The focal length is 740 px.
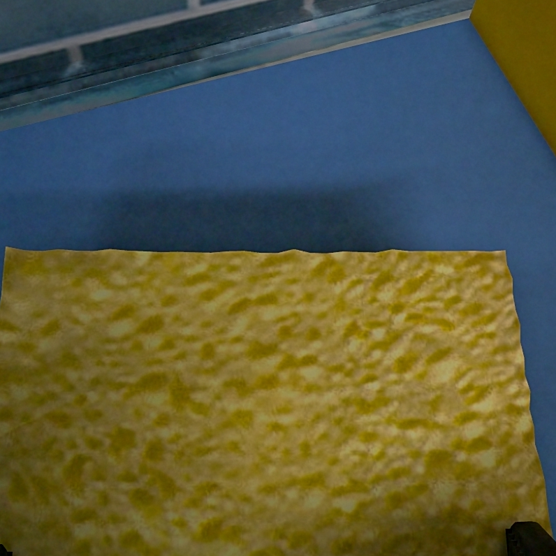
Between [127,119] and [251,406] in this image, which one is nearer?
[251,406]

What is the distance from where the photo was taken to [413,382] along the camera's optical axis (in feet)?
0.341

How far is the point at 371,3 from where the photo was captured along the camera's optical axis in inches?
15.56

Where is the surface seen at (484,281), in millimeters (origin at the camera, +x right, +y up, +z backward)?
(31, -1, -111)

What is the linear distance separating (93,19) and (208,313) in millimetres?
285

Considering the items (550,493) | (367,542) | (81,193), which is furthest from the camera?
(81,193)

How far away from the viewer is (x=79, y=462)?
0.096 m

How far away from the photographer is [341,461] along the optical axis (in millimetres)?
98

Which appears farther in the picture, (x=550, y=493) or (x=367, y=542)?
(x=550, y=493)

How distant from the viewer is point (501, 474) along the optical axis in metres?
0.099

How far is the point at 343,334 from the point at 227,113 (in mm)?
78

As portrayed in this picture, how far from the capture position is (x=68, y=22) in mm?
346

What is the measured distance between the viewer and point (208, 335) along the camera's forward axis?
105 millimetres

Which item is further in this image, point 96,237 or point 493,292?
point 96,237

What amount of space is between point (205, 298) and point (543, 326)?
0.073 m

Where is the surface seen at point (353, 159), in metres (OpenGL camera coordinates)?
(0.017, 0.026, -0.161)

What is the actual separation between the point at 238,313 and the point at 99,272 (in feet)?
0.071

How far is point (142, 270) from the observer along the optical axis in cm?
10.9

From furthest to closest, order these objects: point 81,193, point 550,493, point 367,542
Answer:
point 81,193 → point 550,493 → point 367,542

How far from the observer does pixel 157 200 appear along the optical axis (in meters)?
0.155

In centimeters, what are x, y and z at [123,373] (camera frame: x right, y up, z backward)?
(-2.1, -1.3, -10.2)

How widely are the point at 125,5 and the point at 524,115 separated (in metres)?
0.240
